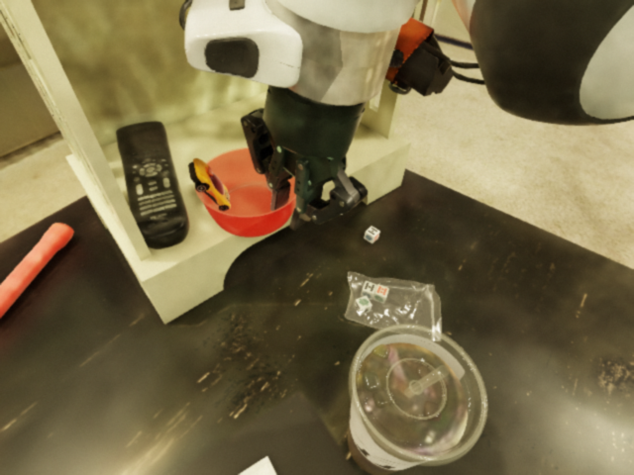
* **closest between the spot at pixel (527, 335) and the spot at pixel (625, 210):** The spot at pixel (527, 335)
* **closest between the spot at pixel (590, 34) and the spot at pixel (558, 312):** The spot at pixel (590, 34)
* **closest between the spot at pixel (363, 273) and the spot at pixel (540, 465):** The spot at pixel (540, 465)
* **camera range to the badminton racket at (43, 252):** 47 cm
* **depth of the spot at pixel (223, 359):** 41 cm
* **3D dist the spot at pixel (590, 34) to the badminton racket at (43, 252):** 56 cm
